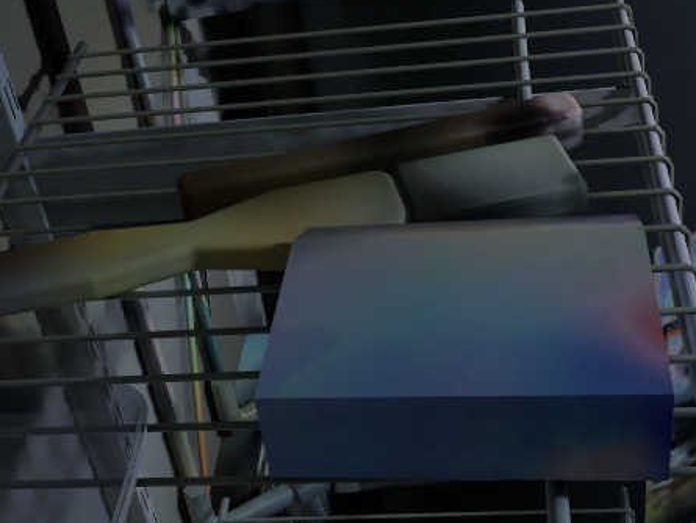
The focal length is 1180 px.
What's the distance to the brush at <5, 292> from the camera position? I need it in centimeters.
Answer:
44.8
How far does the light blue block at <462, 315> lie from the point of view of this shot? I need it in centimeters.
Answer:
37.0
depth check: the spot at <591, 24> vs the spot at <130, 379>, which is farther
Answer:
spot at <591, 24>
